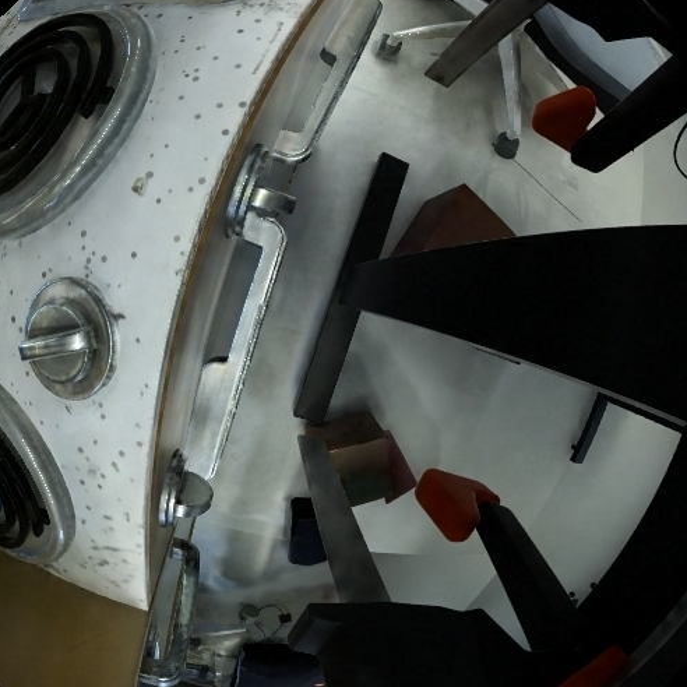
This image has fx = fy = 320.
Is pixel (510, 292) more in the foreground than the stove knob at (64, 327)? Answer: No.
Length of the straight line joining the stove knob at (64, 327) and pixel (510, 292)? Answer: 23.3 centimeters.
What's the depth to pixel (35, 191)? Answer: 8.2 centimeters.
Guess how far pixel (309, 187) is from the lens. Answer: 63.5 centimeters.
